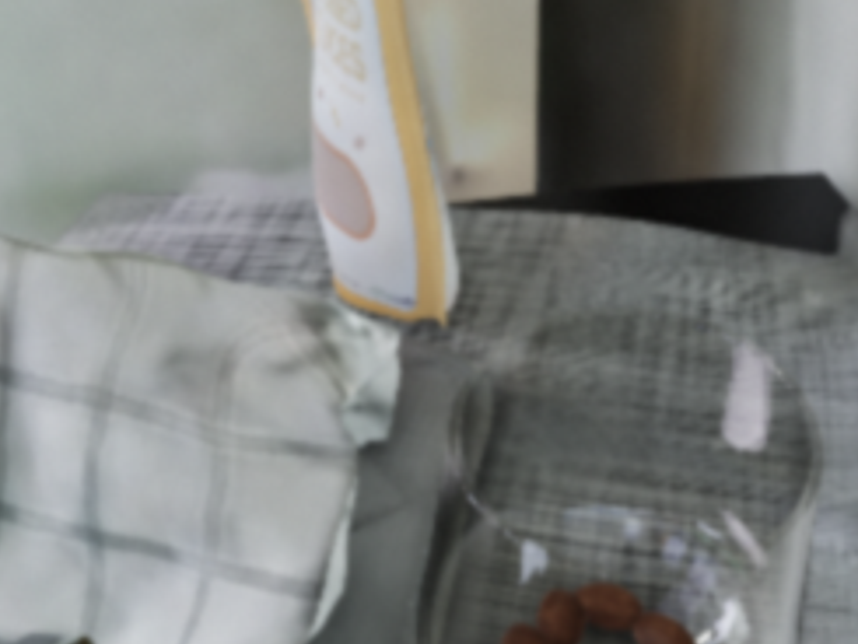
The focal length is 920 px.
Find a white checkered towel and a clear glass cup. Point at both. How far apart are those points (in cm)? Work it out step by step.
White checkered towel: pixel (166, 512), depth ≈ 22.9 cm
Clear glass cup: pixel (600, 432), depth ≈ 22.9 cm
Gap across the image ≈ 11.5 cm
Depth gap = 22.9 - 22.9 = 0.0 cm
Distance = √(gap across the image² + depth gap²) = √(11.5² + 0.0²) = 11.5 cm
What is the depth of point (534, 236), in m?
0.399
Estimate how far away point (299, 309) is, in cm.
24.8
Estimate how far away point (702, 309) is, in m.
0.366
